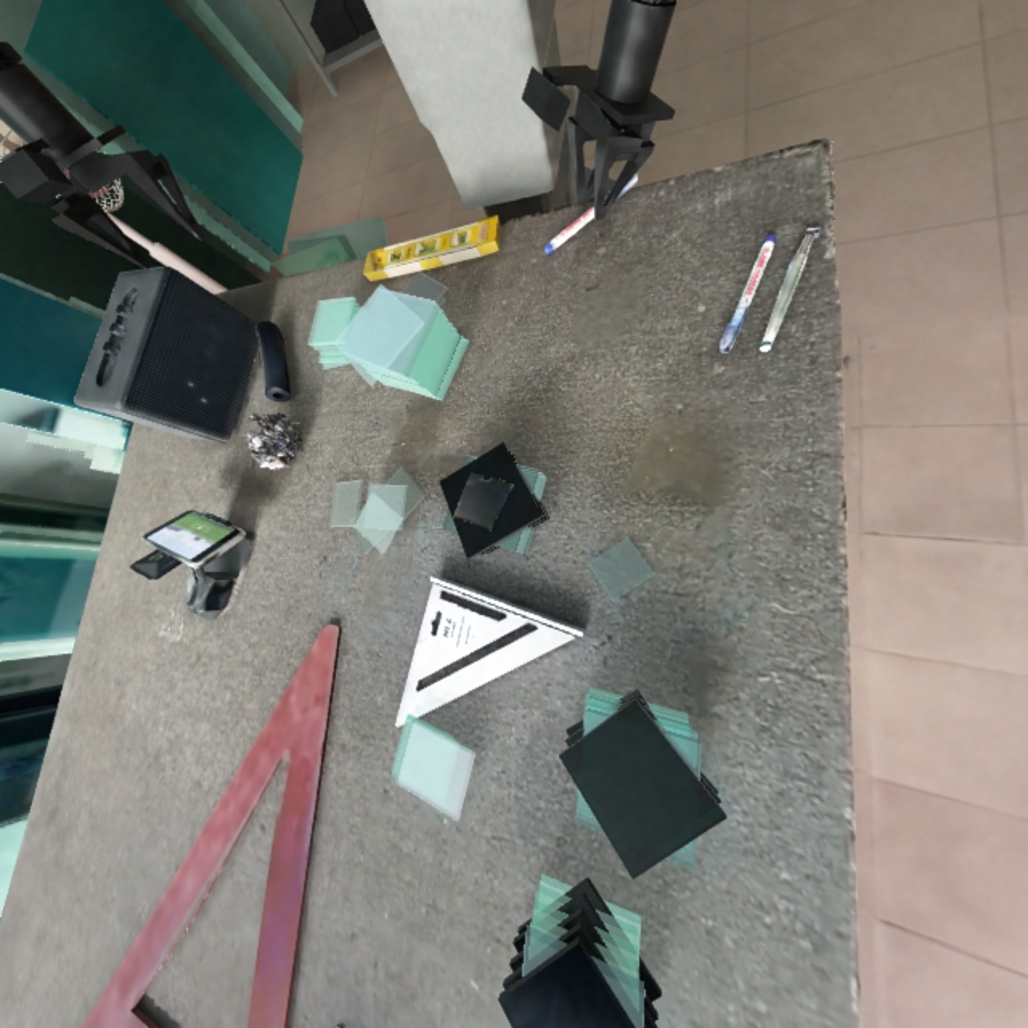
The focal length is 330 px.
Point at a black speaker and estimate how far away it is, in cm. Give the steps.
Position in the image: (180, 368)
Endpoints: (150, 427), (195, 282)
Size in pixels = sqrt((195 - 150)^2 + (427 - 282)^2) = 152 px
Physical size ≈ 24.1 cm
Distance = focal length * physical size / size in pixels = 330 * 24.1 / 152 = 52.3 cm
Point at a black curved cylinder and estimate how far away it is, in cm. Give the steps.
Position in the image: (273, 346)
Endpoints: (268, 321), (279, 401)
Size in pixels = sqrt((279 - 268)^2 + (401 - 321)^2) = 81 px
Physical size ≈ 14.9 cm
Distance = focal length * physical size / size in pixels = 330 * 14.9 / 81 = 60.7 cm
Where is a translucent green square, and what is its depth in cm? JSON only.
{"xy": [633, 996], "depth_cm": 25.2}
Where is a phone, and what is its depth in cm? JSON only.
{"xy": [204, 537], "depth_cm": 50.1}
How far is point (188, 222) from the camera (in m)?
0.432
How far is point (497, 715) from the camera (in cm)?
38.0
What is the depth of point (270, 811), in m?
0.460
